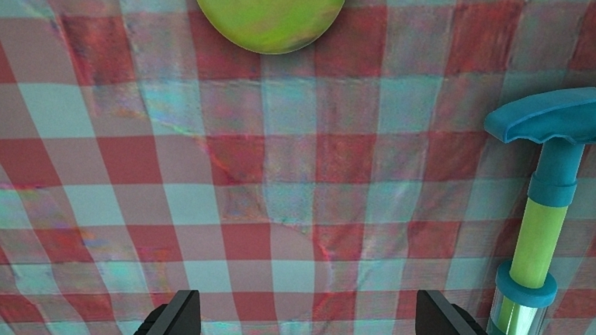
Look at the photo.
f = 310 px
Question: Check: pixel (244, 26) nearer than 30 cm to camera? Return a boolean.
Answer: true

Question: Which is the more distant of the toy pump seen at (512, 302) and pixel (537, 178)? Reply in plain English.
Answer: The toy pump seen at (512, 302), I'd say.

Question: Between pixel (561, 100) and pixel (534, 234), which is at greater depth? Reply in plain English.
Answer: Pixel (534, 234).

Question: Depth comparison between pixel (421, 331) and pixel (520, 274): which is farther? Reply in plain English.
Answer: Pixel (520, 274) is further away.

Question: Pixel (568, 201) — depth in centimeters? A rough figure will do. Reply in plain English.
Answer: 16 cm or so.

